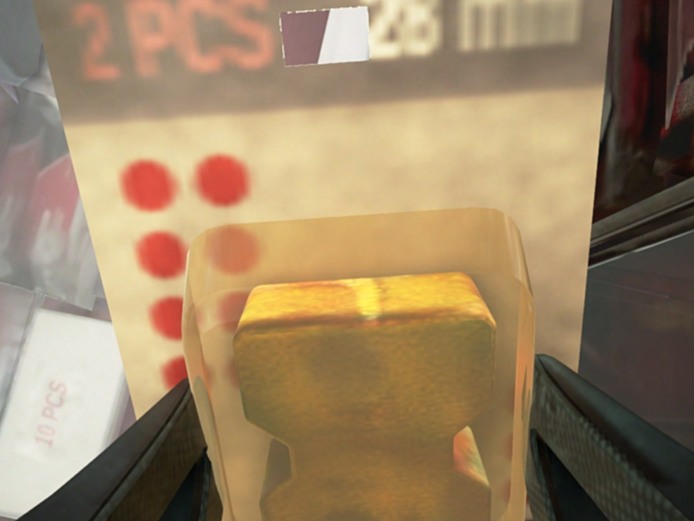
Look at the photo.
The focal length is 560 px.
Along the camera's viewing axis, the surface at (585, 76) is 9.2 cm out.
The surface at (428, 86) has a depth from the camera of 9.2 cm.
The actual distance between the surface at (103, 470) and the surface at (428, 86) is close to 7.4 cm.
